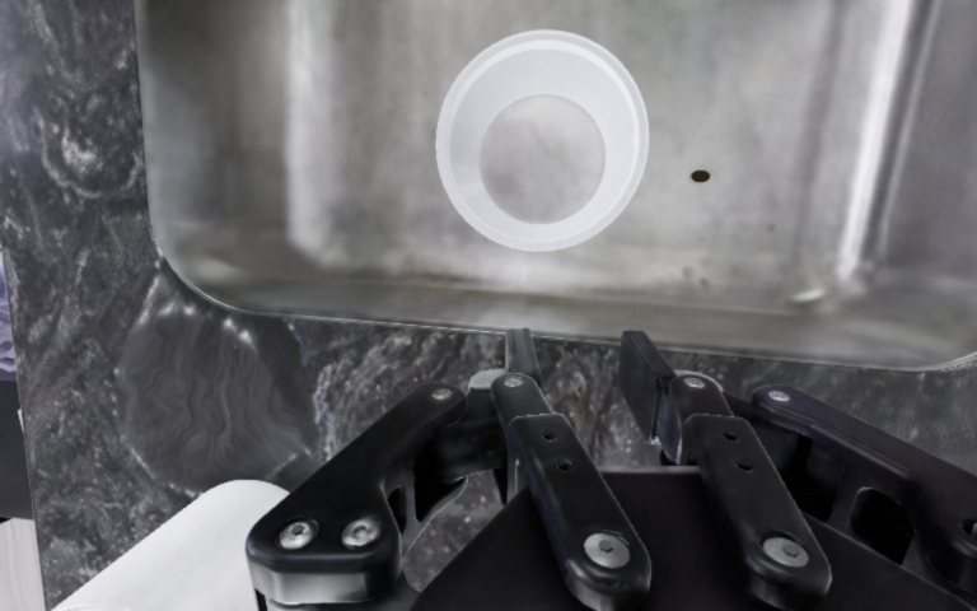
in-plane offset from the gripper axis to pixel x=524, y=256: left by 3 mm and down by 10 mm
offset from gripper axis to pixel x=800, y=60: right by 169 mm and up by 117 mm
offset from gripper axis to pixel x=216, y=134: left by 181 mm and up by 72 mm
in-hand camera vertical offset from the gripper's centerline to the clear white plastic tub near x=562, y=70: up by 109 mm
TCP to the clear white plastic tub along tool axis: 168 mm
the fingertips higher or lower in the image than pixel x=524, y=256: lower
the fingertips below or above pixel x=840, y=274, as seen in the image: below
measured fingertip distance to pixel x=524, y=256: 185 mm
